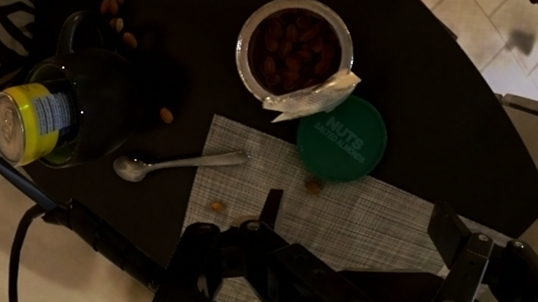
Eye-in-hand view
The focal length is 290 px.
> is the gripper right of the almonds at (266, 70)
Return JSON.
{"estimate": true}
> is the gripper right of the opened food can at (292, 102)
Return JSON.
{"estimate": true}
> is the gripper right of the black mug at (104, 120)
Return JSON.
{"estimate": true}
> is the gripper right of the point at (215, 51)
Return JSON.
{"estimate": true}
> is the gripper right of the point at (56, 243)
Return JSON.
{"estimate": true}
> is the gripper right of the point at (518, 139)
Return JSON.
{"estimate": false}
